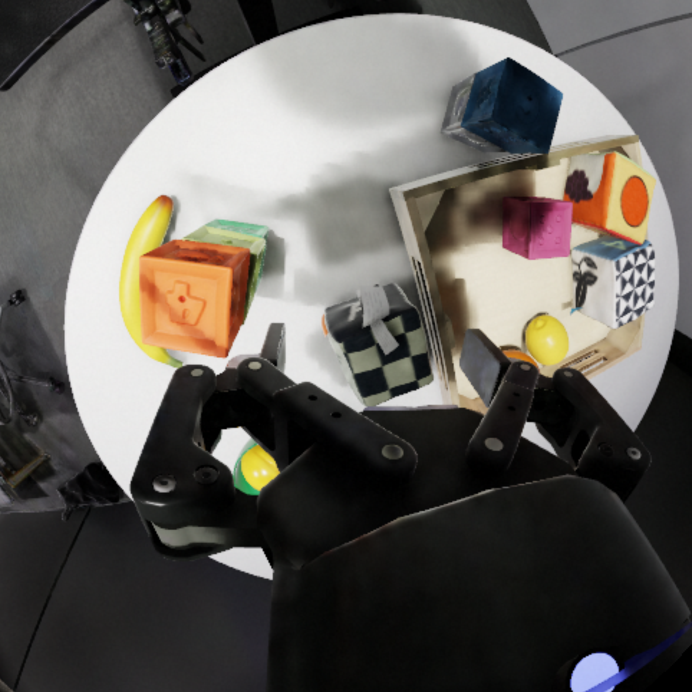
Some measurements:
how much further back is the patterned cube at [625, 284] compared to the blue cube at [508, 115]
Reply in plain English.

That's about 9.5cm.

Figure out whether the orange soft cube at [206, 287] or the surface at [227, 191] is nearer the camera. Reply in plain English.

It looks like the orange soft cube at [206, 287] is nearer.

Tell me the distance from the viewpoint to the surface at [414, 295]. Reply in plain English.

Roughly 35.3cm from the viewpoint.

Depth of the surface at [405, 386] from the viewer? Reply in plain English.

I'd estimate 30.5cm.

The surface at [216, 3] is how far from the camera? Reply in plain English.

That's 62.7cm.

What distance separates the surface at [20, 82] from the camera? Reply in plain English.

Approximately 59.0cm.

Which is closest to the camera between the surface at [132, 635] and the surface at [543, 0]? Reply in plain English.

The nearer one is the surface at [543, 0].

